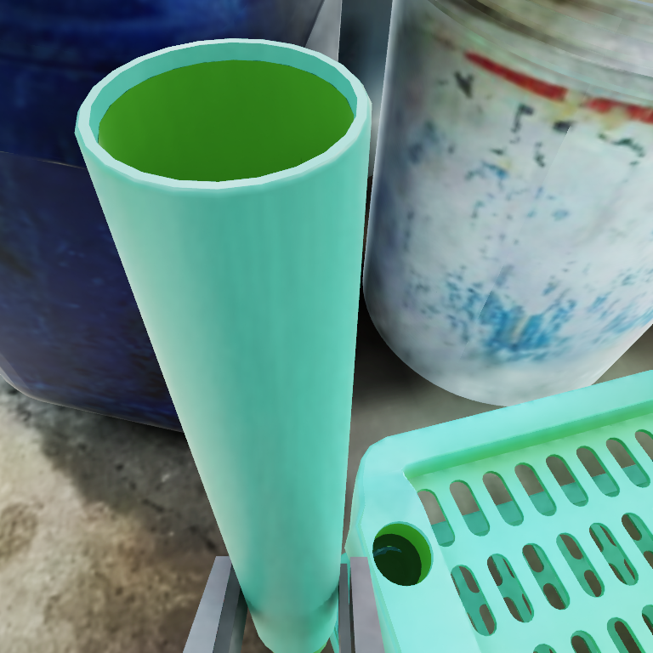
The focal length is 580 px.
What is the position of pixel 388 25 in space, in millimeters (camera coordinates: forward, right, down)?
(527, 56, -275)

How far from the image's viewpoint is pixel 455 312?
0.438m

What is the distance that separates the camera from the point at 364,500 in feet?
0.729

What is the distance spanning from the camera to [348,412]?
0.075 meters

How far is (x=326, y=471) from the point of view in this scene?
0.254 feet

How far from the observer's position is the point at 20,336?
386mm

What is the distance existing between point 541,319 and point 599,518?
183mm

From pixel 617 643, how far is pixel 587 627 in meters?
0.205

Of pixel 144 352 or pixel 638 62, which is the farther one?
pixel 144 352

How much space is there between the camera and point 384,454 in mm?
249

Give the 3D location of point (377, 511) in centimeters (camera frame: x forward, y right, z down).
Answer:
(21.5, 1.9, 6.9)

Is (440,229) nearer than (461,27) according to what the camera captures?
No

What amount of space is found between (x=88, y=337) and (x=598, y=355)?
37.6 cm

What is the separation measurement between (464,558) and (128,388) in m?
0.275

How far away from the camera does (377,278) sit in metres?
0.513

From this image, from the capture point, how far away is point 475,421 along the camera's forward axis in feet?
0.859

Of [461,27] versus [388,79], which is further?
[388,79]
